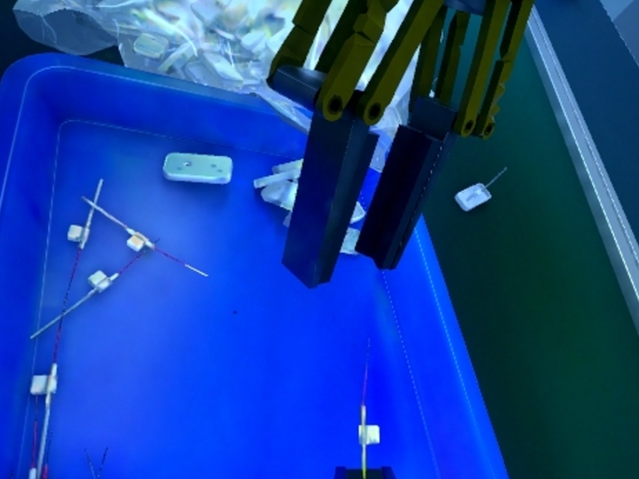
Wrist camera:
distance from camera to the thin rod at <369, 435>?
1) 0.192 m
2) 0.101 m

1)

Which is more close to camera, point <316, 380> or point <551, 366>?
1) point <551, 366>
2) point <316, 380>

2)

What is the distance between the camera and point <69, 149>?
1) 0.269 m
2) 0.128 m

1)

